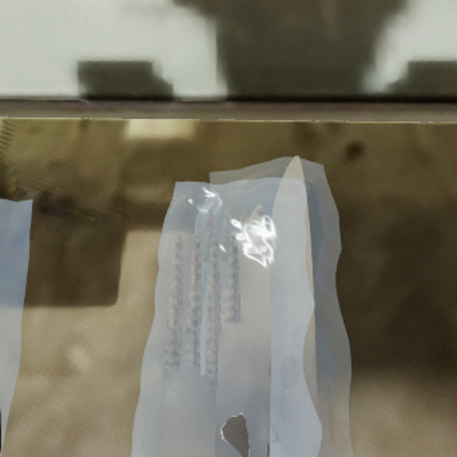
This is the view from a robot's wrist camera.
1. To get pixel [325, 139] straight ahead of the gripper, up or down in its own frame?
up
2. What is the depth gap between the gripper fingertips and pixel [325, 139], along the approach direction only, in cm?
7.8cm
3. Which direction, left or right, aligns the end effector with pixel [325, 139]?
right
